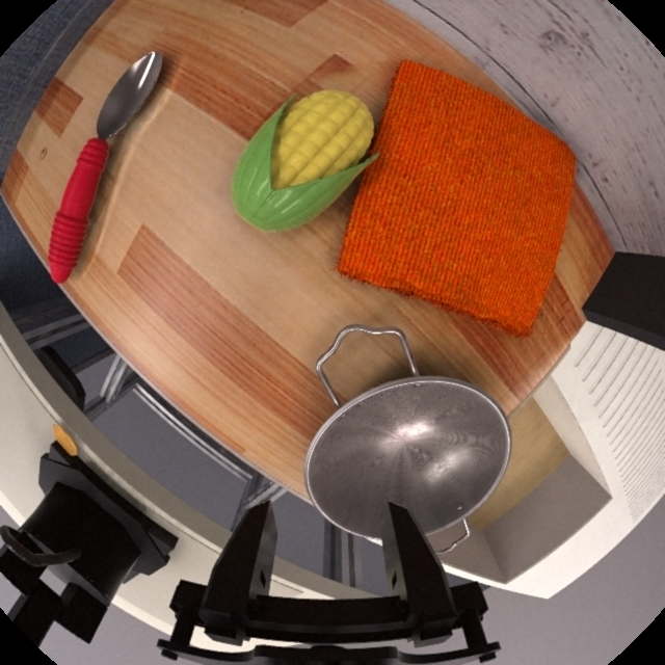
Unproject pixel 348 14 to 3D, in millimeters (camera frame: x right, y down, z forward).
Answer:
(9, -170, 93)

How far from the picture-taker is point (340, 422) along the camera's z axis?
0.416ft

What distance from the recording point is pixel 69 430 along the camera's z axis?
6.64 inches

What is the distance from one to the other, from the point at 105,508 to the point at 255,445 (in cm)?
17.1

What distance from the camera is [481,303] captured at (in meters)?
0.122

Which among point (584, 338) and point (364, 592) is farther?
point (364, 592)

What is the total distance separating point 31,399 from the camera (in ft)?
0.527

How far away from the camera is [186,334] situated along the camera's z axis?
5.47 inches

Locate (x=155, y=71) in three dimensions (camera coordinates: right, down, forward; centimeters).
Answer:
(-9.5, -14.1, 9.5)

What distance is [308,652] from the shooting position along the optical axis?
33 millimetres

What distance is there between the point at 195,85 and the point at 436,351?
0.613 feet

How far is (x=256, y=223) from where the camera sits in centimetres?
9.8

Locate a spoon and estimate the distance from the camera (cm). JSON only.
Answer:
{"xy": [130, 100], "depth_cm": 10.1}

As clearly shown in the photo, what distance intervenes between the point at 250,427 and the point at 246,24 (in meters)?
0.227

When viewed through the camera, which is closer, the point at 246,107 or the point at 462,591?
the point at 462,591

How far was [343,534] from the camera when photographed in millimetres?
365

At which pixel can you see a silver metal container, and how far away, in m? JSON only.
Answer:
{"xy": [384, 455], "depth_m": 0.153}

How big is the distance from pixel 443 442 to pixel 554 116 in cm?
18.4

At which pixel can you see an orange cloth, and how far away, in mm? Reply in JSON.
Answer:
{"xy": [500, 189], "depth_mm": 109}

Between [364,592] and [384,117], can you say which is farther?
[364,592]
